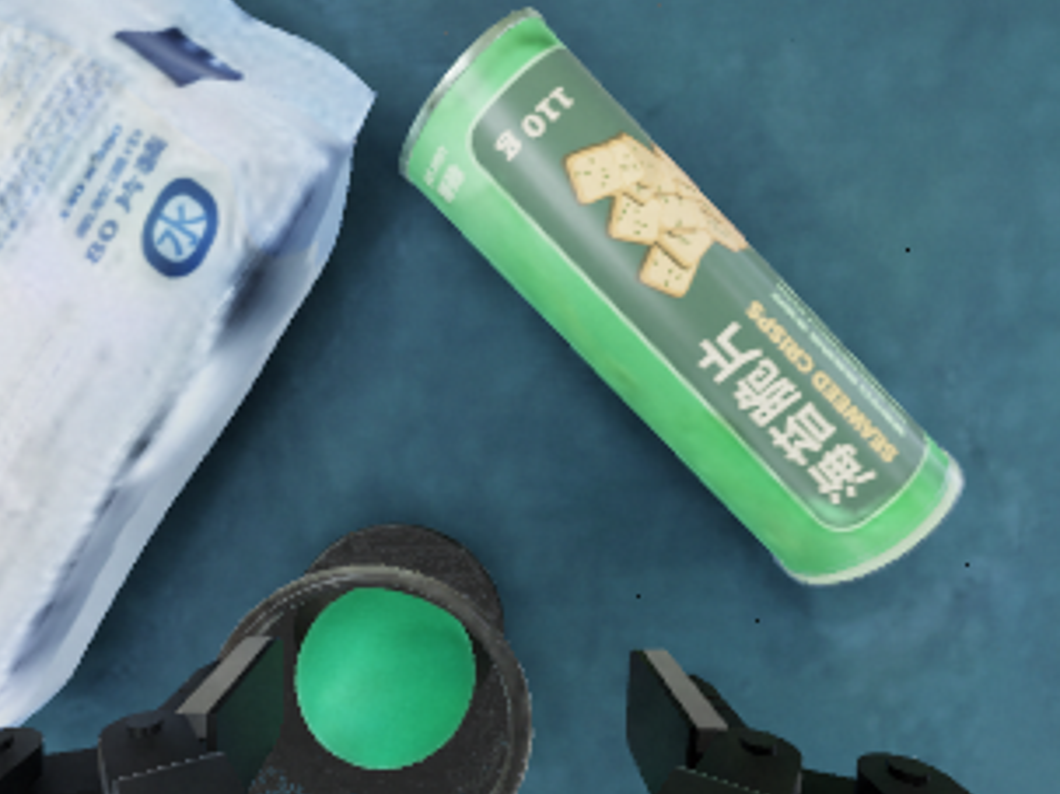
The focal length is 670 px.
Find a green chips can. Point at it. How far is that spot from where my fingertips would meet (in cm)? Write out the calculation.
Where the fingertips would meet: pixel (455, 687), depth ≈ 14.6 cm
Green chips can: pixel (792, 449), depth ≈ 20.2 cm
Forward = object depth − fingertip depth = 20.2 − 14.6 = 5.6 cm
Right of the fingertips ≈ 10.1 cm
Down from the fingertips ≈ -5.2 cm
Total distance = √(forward² + right² + down²) = √(5.6² + 10.1² + (-5.2)²) = 12.7 cm
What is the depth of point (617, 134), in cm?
19.6
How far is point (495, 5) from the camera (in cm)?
25.0
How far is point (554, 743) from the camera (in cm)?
27.5
